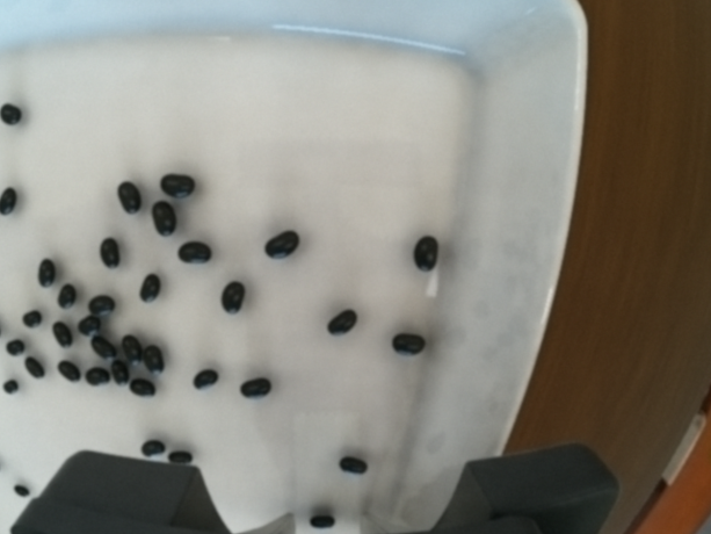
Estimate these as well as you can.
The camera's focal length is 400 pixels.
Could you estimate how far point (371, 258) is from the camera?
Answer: 11.0 cm
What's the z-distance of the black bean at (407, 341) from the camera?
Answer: 11.2 cm
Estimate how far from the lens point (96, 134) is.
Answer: 9.4 cm
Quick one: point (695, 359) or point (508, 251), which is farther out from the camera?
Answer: Point (695, 359)
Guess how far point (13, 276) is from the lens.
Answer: 10.1 cm
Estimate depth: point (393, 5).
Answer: 8.0 cm
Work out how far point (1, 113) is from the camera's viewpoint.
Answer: 8.2 cm
